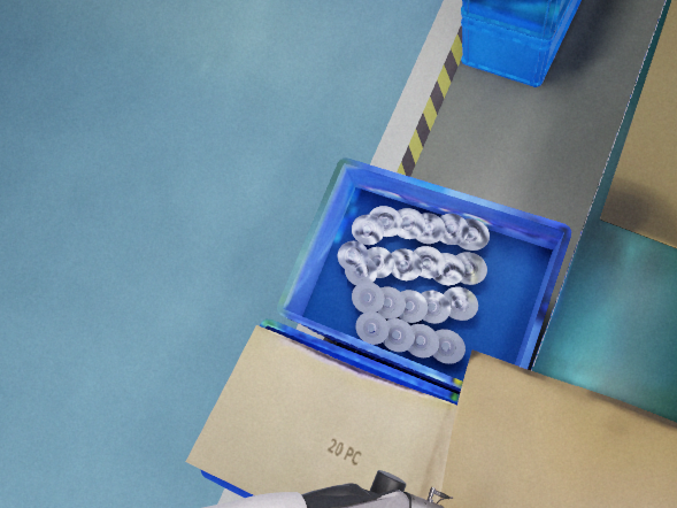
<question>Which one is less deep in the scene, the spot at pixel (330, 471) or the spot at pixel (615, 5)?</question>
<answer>the spot at pixel (330, 471)</answer>
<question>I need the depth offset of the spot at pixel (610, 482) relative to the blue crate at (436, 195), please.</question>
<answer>around -0.33 meters</answer>
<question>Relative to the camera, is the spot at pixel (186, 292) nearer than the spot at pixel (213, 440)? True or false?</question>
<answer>false</answer>
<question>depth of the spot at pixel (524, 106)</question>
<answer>around 2.17 meters</answer>
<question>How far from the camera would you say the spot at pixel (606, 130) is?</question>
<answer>around 2.09 meters</answer>
